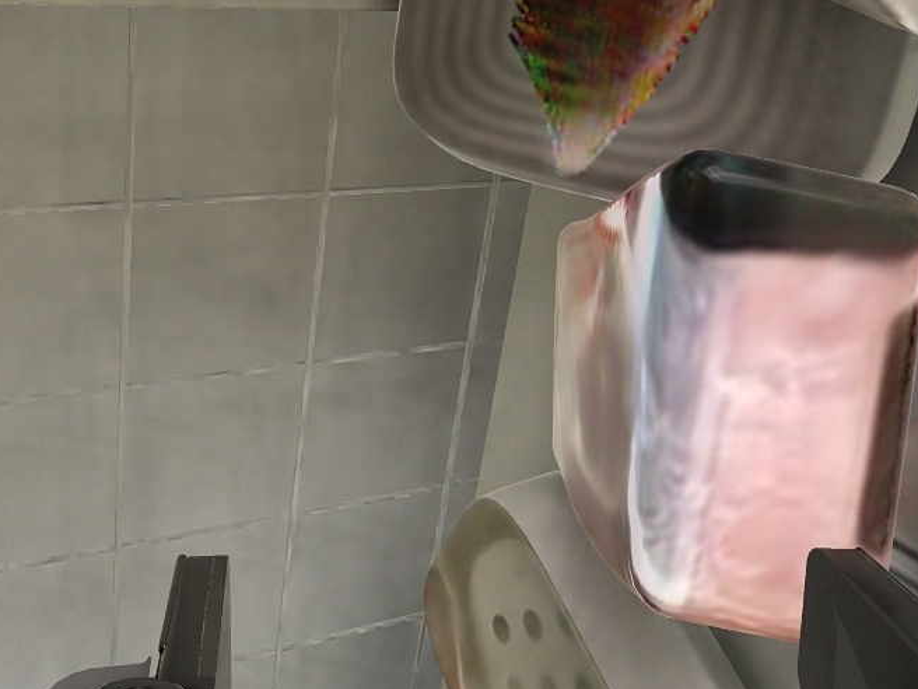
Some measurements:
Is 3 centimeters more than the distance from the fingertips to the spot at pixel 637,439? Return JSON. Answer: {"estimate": false}
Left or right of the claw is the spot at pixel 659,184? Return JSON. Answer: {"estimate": "right"}
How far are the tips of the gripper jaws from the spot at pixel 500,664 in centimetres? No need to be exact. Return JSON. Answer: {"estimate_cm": 22}
